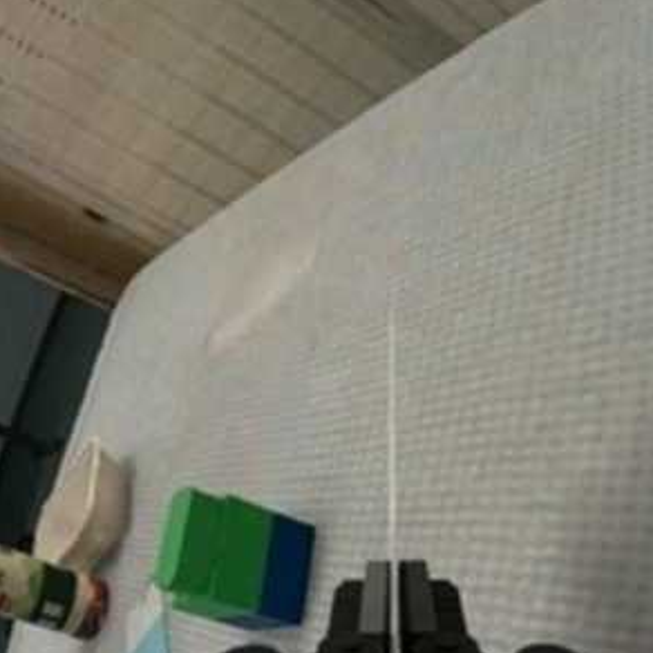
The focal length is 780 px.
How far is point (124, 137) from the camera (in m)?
1.071
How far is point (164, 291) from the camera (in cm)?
96.7
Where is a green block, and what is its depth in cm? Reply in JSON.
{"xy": [220, 569], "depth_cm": 42.1}
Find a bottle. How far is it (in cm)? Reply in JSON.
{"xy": [65, 611], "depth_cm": 66.8}
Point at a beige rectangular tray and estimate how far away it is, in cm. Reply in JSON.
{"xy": [92, 497], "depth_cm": 71.8}
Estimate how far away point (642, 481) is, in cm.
30.4
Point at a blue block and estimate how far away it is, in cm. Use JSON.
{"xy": [285, 604], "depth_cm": 44.1}
